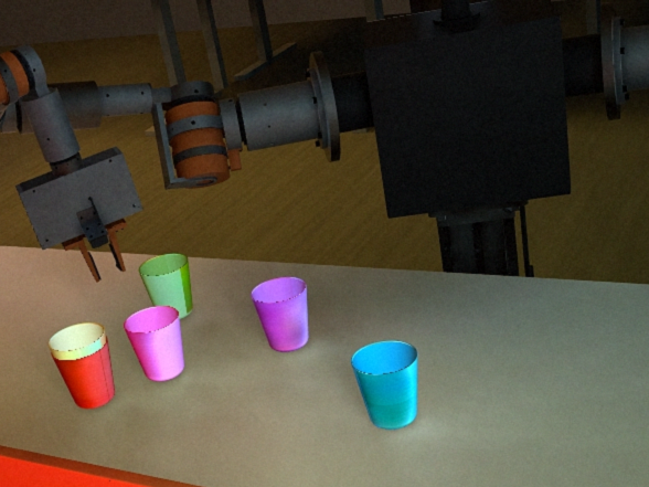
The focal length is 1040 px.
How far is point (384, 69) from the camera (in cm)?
155.7
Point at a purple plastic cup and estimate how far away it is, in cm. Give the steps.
Location: (273, 308)
Edge pixels: (278, 277), (281, 352)
Size in pixels = sqrt((281 - 278)**2 + (352 - 277)**2) = 75 px
Physical size ~ 10.4 cm
Distance from the camera = focal length * physical size / size in pixels = 1040 * 10.4 / 75 = 144.2 cm
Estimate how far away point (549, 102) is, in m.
1.548
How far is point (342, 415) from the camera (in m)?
1.242
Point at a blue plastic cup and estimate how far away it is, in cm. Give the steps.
Location: (391, 362)
Edge pixels: (384, 340), (384, 428)
Size in pixels = 428 - 340 = 88 px
Physical size ~ 10.2 cm
Distance from the camera = focal length * physical size / size in pixels = 1040 * 10.2 / 88 = 120.5 cm
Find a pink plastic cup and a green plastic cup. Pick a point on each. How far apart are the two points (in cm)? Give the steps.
Pink plastic cup: at (146, 325), depth ~ 142.4 cm
Green plastic cup: at (160, 288), depth ~ 152.3 cm
Offset across the image ~ 5.4 cm
Depth offset = 152.3 - 142.4 = 9.9 cm
Total distance = sqrt(offset across the image**2 + depth offset**2) = sqrt(5.4**2 + 9.9**2) = 11.3 cm
